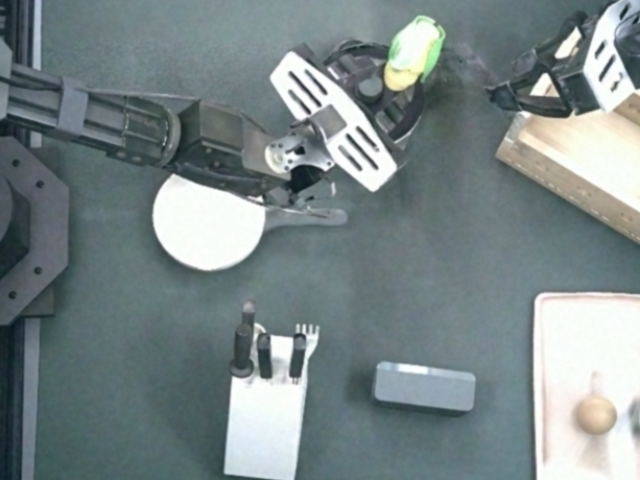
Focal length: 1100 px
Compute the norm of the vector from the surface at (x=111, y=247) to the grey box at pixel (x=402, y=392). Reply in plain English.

The surface at (x=111, y=247) and the grey box at pixel (x=402, y=392) are 0.349 m apart.

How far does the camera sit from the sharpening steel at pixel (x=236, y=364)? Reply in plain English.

The camera sees the sharpening steel at pixel (x=236, y=364) at a depth of 1.012 m.

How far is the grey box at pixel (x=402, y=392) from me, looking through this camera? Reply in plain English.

The grey box at pixel (x=402, y=392) is at a depth of 1.093 m.

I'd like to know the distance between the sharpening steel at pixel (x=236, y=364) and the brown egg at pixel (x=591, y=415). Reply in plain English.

The estimated distance from the brown egg at pixel (x=591, y=415) to the sharpening steel at pixel (x=236, y=364) is 0.371 m.

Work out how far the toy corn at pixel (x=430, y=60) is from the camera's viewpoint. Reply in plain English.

From where the picture was taken, the toy corn at pixel (x=430, y=60) is about 1.057 m away.

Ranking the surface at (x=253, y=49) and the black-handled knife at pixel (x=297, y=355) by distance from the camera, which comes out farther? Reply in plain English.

Between the surface at (x=253, y=49) and the black-handled knife at pixel (x=297, y=355), the one lying at greater depth is the surface at (x=253, y=49).

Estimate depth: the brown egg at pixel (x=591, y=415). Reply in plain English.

From the lens, the brown egg at pixel (x=591, y=415) is about 1.112 m away.

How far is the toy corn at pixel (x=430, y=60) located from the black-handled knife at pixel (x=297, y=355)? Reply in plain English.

Going straight from the toy corn at pixel (x=430, y=60) to the black-handled knife at pixel (x=297, y=355) covers 0.312 m.

